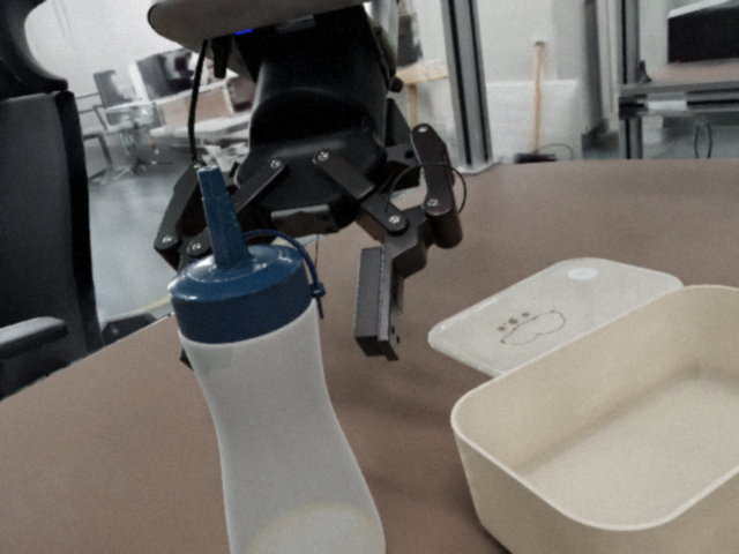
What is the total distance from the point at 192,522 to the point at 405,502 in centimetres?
12.1

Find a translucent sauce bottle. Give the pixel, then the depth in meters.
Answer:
(313, 488), 0.268 meters

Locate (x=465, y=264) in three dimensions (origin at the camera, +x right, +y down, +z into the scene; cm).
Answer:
(9.5, -1.2, 63.4)

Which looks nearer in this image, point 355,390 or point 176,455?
point 176,455

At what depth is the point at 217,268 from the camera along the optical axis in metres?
0.251

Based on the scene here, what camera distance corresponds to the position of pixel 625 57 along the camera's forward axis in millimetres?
1397

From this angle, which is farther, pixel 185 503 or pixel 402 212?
pixel 185 503

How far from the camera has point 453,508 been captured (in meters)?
0.334

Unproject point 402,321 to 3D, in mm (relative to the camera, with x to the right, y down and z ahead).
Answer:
(28, 37, 545)

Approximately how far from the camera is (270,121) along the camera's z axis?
0.340 meters

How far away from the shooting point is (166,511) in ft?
1.227

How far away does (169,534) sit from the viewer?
0.355 m

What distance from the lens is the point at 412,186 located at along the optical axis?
1.298ft

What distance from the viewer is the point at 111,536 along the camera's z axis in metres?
0.363

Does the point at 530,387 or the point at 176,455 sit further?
the point at 176,455

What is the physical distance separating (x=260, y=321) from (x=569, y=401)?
0.623ft

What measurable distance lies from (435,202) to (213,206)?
10.3 cm

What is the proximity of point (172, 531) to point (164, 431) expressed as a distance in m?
0.109
